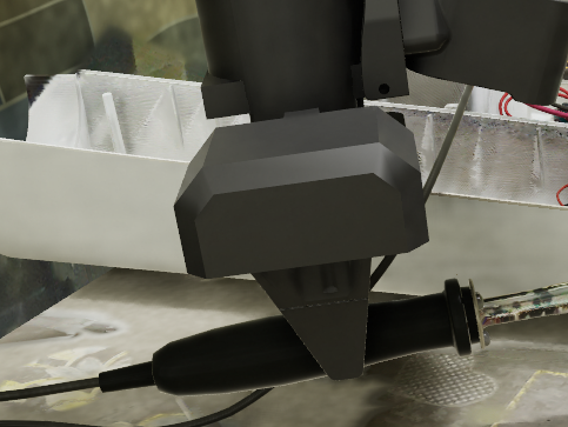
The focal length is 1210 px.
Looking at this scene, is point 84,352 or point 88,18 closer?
point 84,352

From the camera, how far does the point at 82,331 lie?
0.56 metres

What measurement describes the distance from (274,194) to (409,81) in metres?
0.32

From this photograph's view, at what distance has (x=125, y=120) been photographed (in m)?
0.68

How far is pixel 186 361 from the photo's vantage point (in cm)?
40.3

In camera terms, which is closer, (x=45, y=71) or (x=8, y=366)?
(x=8, y=366)

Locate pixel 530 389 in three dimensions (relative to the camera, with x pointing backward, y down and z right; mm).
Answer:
(-446, 65, 92)

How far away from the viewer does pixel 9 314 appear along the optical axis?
1433mm

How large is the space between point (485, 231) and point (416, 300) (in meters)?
0.08

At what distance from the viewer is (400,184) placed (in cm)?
29.2

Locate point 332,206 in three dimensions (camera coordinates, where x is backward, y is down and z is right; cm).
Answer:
(-29.3, -0.2, 1.2)

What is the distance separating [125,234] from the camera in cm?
57.6

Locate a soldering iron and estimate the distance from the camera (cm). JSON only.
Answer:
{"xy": [418, 331], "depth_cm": 39.5}

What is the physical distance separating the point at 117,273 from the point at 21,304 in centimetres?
85.8

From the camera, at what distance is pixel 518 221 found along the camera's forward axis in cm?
46.4

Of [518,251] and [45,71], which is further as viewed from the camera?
[45,71]

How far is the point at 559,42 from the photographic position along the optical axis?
34.7 cm

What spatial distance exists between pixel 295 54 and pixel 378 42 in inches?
0.93
